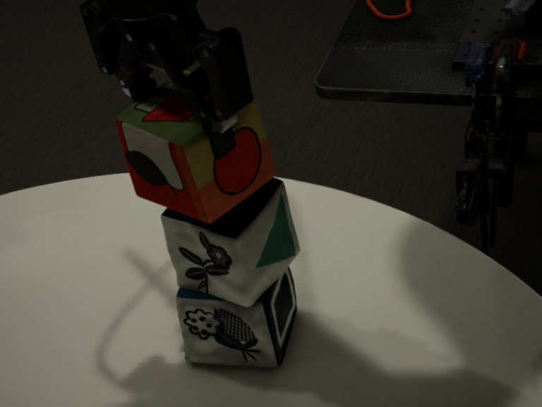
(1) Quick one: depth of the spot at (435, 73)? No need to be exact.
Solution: 115 centimeters
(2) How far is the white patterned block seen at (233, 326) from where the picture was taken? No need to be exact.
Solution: 89 centimeters
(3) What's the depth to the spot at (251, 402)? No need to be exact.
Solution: 89 centimeters
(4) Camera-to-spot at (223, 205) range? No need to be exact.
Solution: 78 centimeters
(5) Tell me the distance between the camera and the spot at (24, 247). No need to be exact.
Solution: 111 centimeters
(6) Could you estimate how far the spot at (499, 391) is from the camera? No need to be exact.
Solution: 86 centimeters
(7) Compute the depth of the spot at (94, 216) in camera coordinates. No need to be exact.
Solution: 113 centimeters
